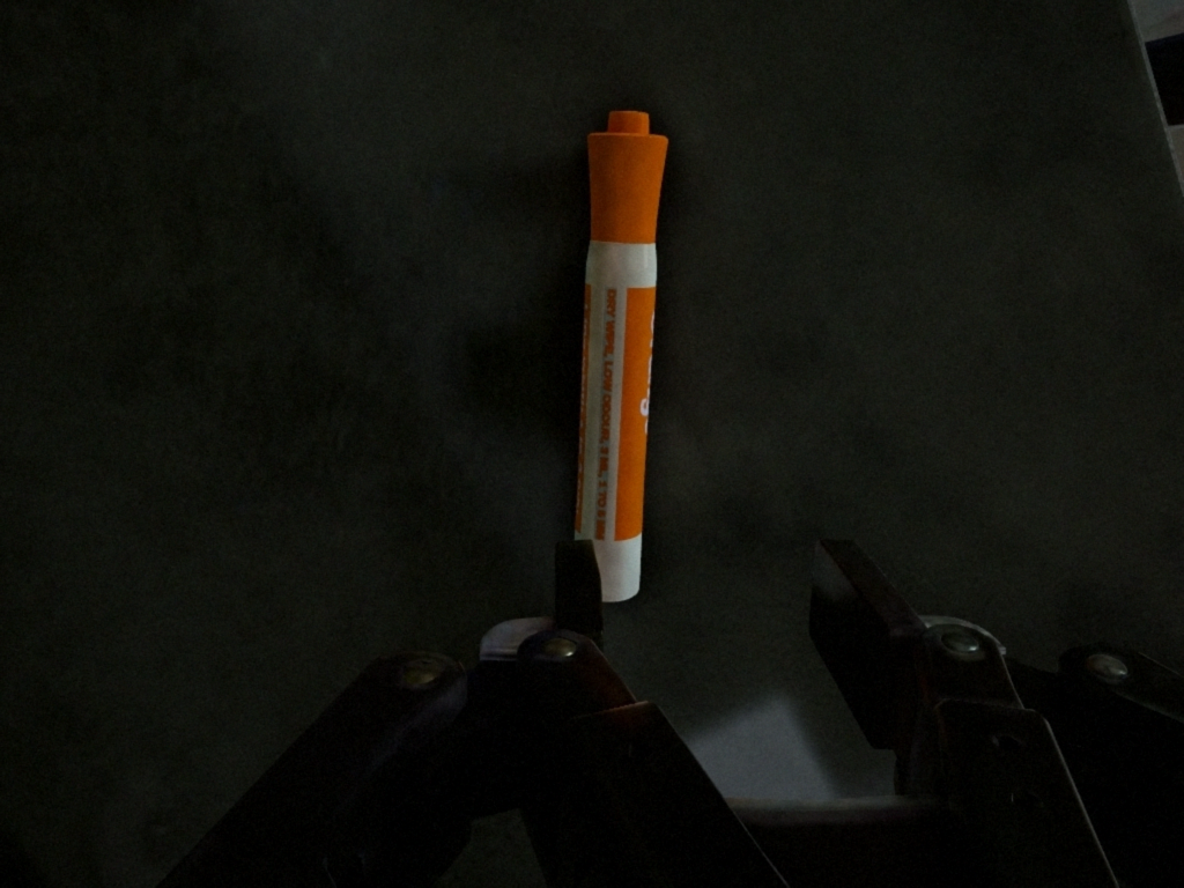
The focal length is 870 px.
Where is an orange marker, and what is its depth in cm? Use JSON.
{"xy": [619, 397], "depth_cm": 21.0}
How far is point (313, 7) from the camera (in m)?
0.198
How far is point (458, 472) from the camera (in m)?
0.232
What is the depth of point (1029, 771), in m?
0.091
